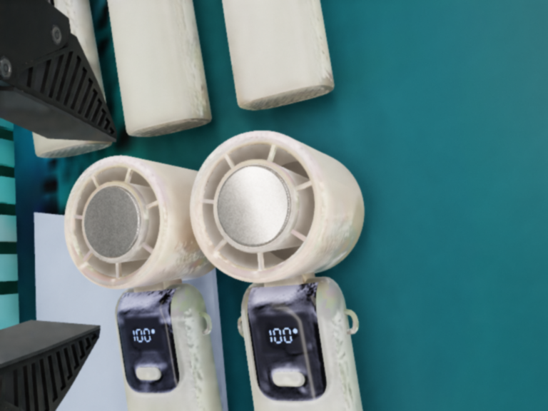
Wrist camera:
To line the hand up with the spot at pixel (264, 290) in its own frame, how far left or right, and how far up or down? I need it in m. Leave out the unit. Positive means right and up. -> 0.071, -0.023
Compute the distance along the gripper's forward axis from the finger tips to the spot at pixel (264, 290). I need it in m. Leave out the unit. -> 0.005
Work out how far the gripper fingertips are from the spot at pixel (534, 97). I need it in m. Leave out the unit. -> 0.186
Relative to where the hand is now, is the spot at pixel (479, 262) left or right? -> right
